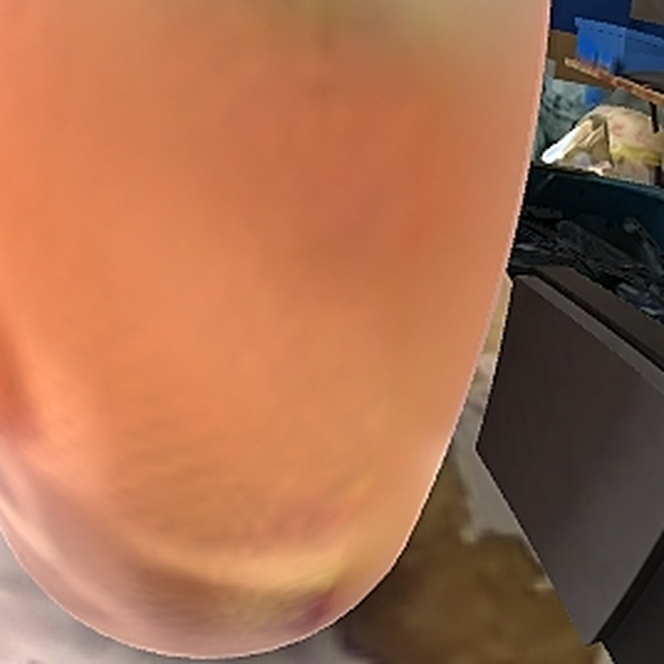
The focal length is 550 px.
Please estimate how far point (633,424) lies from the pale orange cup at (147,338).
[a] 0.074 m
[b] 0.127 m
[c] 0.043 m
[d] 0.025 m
c
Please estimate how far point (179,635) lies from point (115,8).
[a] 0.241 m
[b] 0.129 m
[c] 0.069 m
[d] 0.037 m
c
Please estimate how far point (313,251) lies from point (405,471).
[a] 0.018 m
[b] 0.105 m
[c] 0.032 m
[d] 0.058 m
c
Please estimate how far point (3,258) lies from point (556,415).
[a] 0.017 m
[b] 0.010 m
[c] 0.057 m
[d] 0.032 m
c
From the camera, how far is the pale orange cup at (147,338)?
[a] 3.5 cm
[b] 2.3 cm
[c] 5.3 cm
a
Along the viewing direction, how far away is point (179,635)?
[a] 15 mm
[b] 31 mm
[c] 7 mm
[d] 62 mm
d
